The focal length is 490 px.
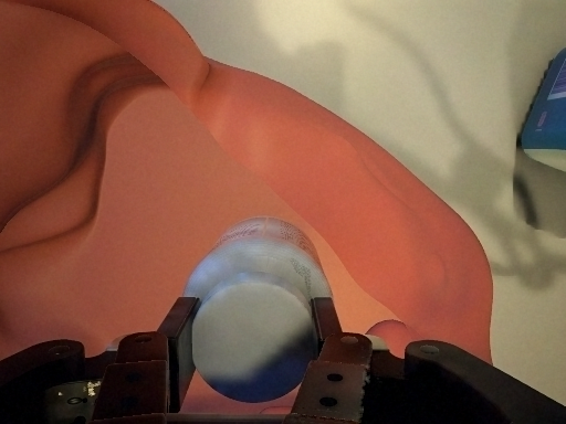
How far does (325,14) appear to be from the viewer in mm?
243

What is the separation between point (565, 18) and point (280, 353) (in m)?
0.22

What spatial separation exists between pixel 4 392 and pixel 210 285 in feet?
0.25

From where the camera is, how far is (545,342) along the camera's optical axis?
26.9cm

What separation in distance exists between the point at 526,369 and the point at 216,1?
255 millimetres

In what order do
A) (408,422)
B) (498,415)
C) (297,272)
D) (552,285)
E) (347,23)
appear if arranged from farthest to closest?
(552,285) → (347,23) → (297,272) → (408,422) → (498,415)

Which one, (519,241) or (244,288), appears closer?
(244,288)

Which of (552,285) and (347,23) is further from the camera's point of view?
(552,285)

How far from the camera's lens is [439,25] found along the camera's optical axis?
245 mm

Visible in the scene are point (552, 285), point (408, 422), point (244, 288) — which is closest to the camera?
point (408, 422)

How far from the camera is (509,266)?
26.2 centimetres

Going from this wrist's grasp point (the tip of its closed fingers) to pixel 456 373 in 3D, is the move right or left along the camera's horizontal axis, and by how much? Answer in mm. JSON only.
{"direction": "right", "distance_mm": 45}

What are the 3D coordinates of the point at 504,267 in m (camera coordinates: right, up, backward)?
(0.118, -0.030, -0.262)

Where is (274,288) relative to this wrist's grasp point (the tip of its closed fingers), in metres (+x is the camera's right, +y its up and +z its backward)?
(0.007, 0.016, 0.020)

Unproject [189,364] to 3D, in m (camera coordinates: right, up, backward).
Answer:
(-0.028, -0.046, -0.146)

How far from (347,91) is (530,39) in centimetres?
9.5

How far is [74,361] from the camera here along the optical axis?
4.44 inches

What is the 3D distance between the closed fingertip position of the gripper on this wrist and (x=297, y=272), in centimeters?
2.3

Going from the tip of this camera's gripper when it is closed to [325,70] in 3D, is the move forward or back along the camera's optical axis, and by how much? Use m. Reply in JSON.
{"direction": "forward", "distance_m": 0.079}

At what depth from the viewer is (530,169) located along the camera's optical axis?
0.26 m

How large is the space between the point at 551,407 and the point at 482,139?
0.19 meters

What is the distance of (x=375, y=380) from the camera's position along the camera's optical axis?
0.375 ft

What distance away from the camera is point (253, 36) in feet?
0.80

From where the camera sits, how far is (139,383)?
9.0cm

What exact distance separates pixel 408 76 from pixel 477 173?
62mm

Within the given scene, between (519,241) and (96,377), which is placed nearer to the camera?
(96,377)

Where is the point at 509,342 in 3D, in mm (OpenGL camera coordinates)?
(123, -72, -268)
